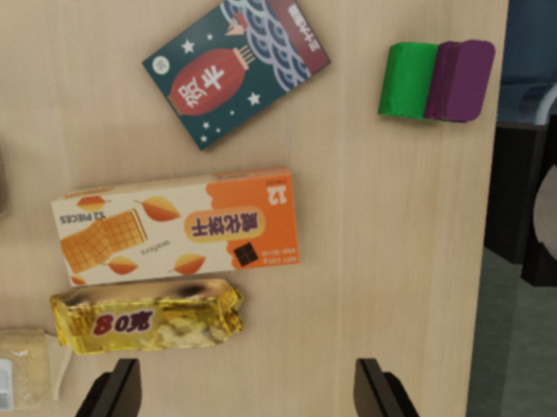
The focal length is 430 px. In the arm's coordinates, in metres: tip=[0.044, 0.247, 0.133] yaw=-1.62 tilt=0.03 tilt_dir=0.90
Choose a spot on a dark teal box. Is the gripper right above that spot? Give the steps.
Dark teal box: at (246, 57)
Going straight down, the gripper lands at: (254, 225)
Gap right in the picture ≈ -0.008 m
Gap up in the picture ≈ 0.149 m
Picture right, in the arm's axes = (cos(yaw), sin(yaw)) = (cos(-1.62), sin(-1.62)) = (-0.049, -0.999)
Picture up, in the arm's axes = (-sin(yaw), cos(yaw)) = (0.999, -0.049)
Move = gap right × picture right + gap up × picture up = -0.008 × (-0.049, -0.999) + 0.149 × (0.999, -0.049) = (0.149, 0.001) m
Goal = tip + move = (0.044, 0.247) + (0.149, 0.001) = (0.193, 0.248) m
Distance to move = √(0.149² + 0.001²) = 0.149 m
Lined up (within 0.02 m)? 0.149 ≥ 0.02, so no
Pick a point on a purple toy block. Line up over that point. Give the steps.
Purple toy block: at (455, 99)
Going straight down, the gripper lands at: (254, 225)
Gap right in the picture ≈ 0.159 m
Gap up in the picture ≈ 0.111 m
Picture right, in the arm's axes = (cos(yaw), sin(yaw)) = (cos(-1.62), sin(-1.62)) = (-0.049, -0.999)
Picture up, in the arm's axes = (-sin(yaw), cos(yaw)) = (0.999, -0.049)
Move = gap right × picture right + gap up × picture up = 0.159 × (-0.049, -0.999) + 0.111 × (0.999, -0.049) = (0.103, -0.164) m
Goal = tip + move = (0.044, 0.247) + (0.103, -0.164) = (0.147, 0.083) m
Distance to move = √(0.103² + (-0.164)²) = 0.194 m
Lined up before the move (within 0.02 m)? 0.194 ≥ 0.02, so no
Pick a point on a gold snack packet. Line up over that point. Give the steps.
Gold snack packet: at (122, 327)
Going straight down, the gripper lands at: (254, 225)
Gap right in the picture ≈ -0.132 m
Gap up in the picture ≈ -0.108 m
Picture right, in the arm's axes = (cos(yaw), sin(yaw)) = (cos(-1.62), sin(-1.62)) = (-0.049, -0.999)
Picture up, in the arm's axes = (-sin(yaw), cos(yaw)) = (0.999, -0.049)
Move = gap right × picture right + gap up × picture up = -0.132 × (-0.049, -0.999) + (-0.108) × (0.999, -0.049) = (-0.101, 0.137) m
Goal = tip + move = (0.044, 0.247) + (-0.101, 0.137) = (-0.057, 0.384) m
Distance to move = √((-0.101)² + 0.137²) = 0.170 m
Lined up before the move (within 0.02 m)? 0.170 ≥ 0.02, so no
